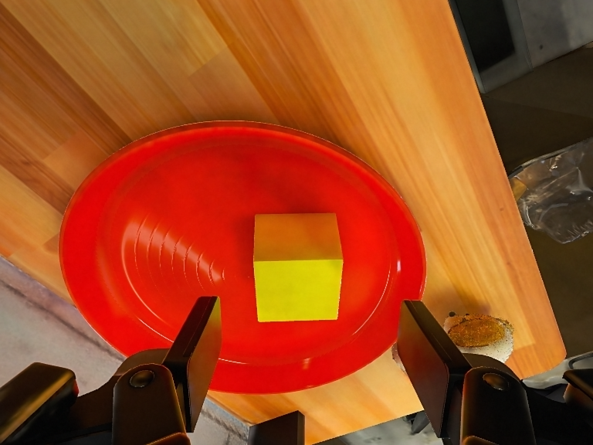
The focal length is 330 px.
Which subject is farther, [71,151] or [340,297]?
[340,297]

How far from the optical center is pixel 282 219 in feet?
0.533

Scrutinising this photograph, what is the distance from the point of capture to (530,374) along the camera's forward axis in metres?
0.248

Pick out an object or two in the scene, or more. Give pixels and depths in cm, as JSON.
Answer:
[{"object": "yellow block", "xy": [310, 290], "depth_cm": 15.8}]

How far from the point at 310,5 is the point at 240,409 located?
0.283 m

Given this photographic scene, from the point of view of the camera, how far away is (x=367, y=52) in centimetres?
13.0

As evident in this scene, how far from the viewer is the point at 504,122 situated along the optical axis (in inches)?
19.04

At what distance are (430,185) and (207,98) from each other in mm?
110

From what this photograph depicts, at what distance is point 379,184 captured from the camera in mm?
141

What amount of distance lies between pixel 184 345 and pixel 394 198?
0.329 ft

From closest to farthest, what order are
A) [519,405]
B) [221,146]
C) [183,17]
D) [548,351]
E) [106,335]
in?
[519,405], [183,17], [221,146], [106,335], [548,351]

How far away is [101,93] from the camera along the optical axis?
5.42 inches

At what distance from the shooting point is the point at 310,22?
0.407ft

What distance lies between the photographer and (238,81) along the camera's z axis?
135 mm

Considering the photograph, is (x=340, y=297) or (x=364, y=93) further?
(x=340, y=297)

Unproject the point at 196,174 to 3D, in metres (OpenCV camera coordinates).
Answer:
(-0.047, -0.022, 0.155)

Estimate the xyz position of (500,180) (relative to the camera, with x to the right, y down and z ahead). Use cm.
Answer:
(9.8, -2.0, 16.0)
